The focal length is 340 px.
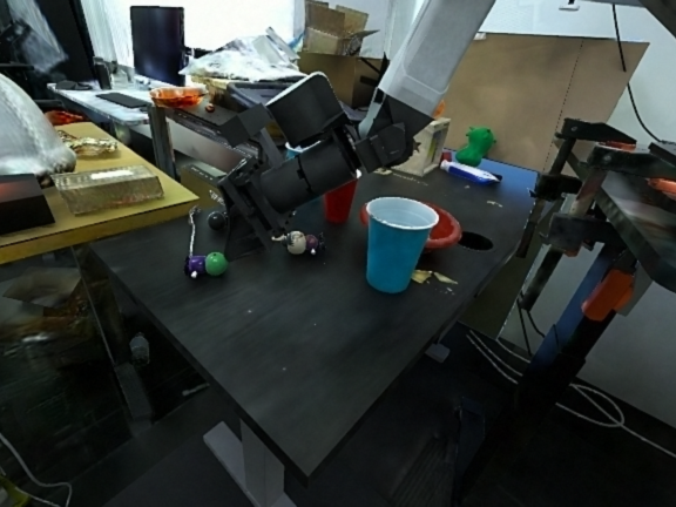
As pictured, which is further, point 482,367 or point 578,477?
point 482,367

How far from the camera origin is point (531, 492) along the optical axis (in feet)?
3.294

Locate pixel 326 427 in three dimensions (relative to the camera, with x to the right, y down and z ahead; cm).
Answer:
(-1.2, 16.2, 31.5)

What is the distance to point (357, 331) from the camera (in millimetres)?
426

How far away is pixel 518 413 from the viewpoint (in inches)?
26.67

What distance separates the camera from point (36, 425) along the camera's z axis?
95.8 centimetres

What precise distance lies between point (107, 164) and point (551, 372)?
39.49 inches

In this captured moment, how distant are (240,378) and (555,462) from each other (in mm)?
1186

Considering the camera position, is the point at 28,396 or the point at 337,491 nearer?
the point at 337,491

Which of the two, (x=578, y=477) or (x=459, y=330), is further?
(x=459, y=330)

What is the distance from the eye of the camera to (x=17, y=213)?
0.472m

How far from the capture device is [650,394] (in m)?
1.268

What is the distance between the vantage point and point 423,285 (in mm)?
525

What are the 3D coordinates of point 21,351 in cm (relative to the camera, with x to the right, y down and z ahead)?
(-115.0, 35.6, 115.8)

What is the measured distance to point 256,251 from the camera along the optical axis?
0.424 metres

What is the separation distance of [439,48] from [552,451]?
4.206 ft

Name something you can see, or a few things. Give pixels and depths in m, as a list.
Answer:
- orange bowl (162,95): 1.117 m
- green purple toy (200,266): 0.474 m
- small box (126,189): 0.583 m
- blue cup (397,223): 0.515 m

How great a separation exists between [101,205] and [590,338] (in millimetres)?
835
